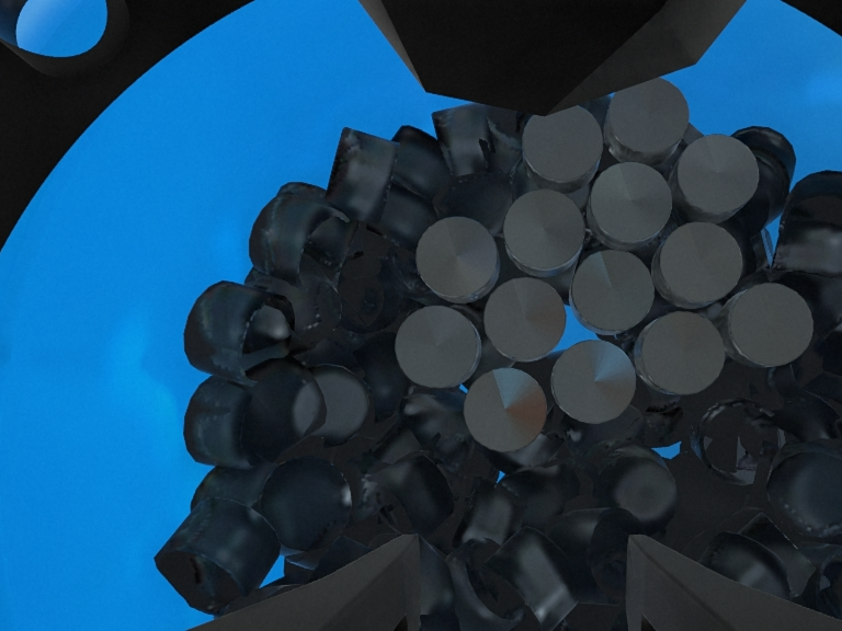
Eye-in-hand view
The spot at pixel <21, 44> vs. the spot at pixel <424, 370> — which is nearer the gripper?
spot at pixel <424, 370>
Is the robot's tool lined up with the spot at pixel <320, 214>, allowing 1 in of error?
no
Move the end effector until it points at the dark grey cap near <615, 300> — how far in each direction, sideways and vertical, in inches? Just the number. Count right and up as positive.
(1.2, 0.7)
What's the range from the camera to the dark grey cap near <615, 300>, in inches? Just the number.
9.6
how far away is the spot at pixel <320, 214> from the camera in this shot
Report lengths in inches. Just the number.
9.4
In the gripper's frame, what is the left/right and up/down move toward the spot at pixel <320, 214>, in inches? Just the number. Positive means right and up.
(-2.6, 1.8)
